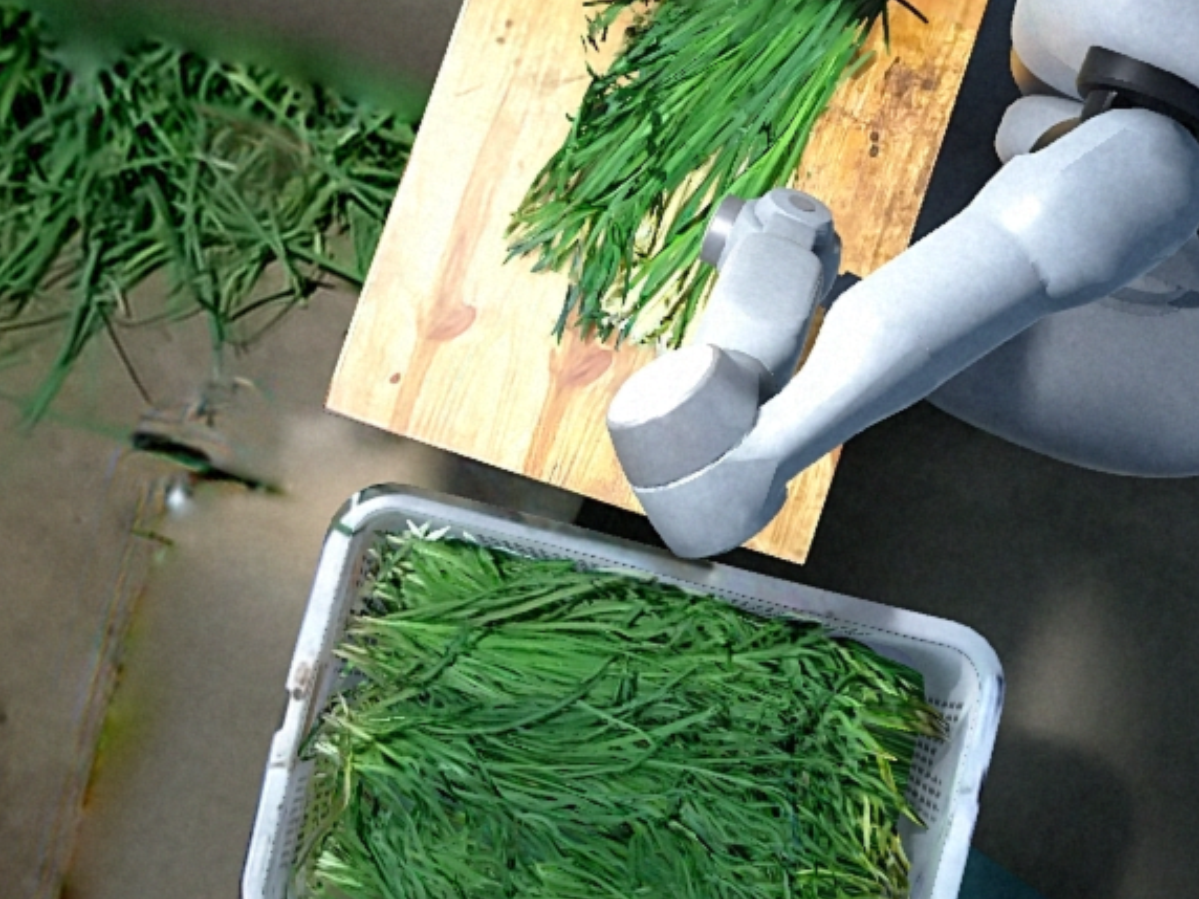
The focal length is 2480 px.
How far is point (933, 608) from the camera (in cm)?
280.7
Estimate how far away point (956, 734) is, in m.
2.49
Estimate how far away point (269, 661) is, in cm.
282.5
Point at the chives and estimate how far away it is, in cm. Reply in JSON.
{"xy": [472, 751], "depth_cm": 250.0}
